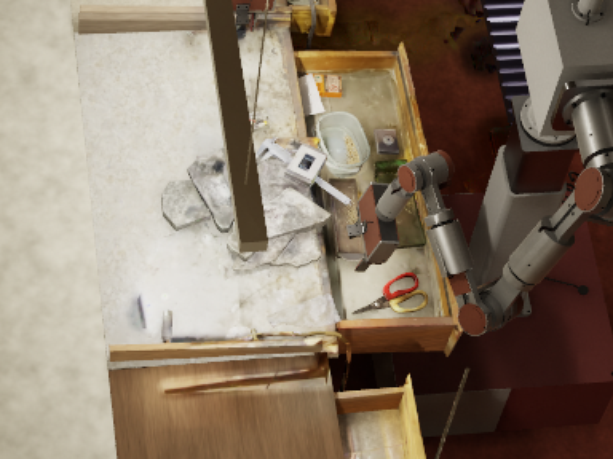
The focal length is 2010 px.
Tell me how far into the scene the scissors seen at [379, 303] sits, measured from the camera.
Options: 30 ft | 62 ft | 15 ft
15 ft
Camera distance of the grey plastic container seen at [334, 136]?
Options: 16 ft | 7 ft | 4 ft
16 ft
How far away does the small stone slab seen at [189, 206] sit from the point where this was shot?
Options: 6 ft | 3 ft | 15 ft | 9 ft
15 ft
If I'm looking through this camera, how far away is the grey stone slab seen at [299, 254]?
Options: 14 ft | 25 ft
14 ft
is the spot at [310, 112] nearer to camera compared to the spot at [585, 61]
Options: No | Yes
No
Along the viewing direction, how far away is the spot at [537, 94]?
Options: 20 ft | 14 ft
14 ft
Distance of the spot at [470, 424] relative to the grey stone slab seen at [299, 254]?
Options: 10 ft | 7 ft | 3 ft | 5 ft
3 ft
